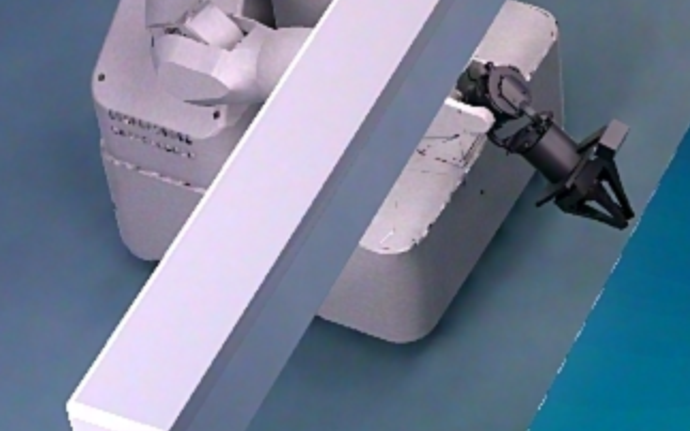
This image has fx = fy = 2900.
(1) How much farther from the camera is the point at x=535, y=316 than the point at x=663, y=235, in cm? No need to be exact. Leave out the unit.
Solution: 91
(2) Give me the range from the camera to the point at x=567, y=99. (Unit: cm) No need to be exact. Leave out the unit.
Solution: 433
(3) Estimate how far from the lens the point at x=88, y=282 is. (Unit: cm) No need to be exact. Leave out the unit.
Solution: 418
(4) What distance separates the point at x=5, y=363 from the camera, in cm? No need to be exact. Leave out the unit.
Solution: 410
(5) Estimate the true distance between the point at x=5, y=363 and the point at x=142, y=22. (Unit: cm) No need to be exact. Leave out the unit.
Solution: 54
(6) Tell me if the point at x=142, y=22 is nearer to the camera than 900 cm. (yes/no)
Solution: yes
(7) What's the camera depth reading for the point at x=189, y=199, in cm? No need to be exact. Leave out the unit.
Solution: 396
